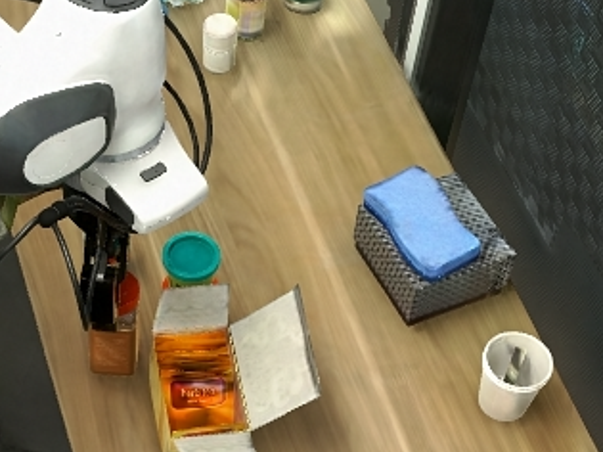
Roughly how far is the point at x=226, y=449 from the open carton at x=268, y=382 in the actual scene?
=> Approx. 0.07 m
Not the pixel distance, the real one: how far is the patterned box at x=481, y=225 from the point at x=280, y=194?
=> Approx. 0.21 m
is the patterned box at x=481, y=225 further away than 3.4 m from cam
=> No
